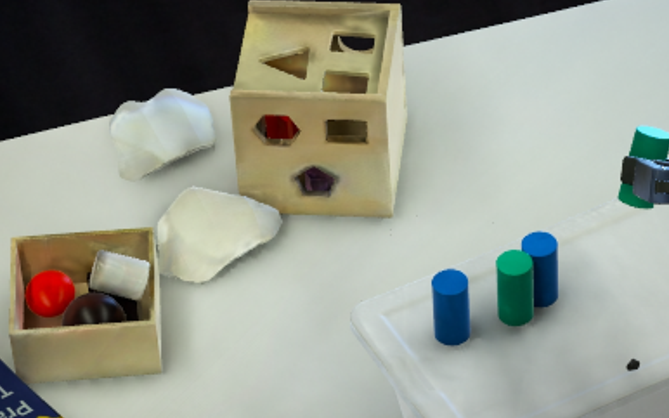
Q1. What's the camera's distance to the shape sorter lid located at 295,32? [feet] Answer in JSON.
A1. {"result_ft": 10.1}

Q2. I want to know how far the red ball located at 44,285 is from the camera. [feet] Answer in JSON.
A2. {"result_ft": 9.9}

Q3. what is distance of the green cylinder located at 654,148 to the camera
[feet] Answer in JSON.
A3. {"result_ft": 8.9}

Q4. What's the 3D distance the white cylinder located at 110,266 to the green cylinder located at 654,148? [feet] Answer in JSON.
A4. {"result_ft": 1.7}

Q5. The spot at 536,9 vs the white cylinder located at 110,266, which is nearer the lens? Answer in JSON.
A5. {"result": "white cylinder located at 110,266"}

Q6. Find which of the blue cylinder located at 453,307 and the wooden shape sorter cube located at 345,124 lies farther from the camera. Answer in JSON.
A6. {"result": "wooden shape sorter cube"}

